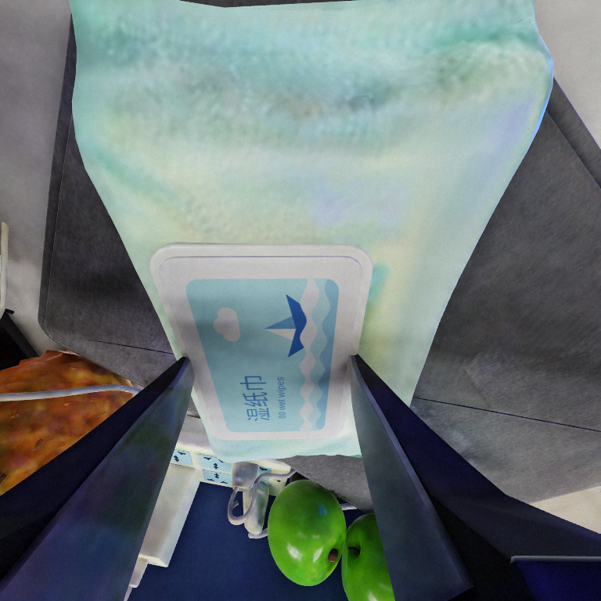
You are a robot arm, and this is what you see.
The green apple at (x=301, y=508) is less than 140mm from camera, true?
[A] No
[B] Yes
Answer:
[A]
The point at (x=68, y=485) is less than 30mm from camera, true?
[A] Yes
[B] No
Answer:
[B]
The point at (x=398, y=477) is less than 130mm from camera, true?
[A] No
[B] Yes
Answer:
[B]
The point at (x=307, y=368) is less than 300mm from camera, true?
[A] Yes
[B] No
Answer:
[A]
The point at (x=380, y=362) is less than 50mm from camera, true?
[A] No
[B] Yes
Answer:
[A]
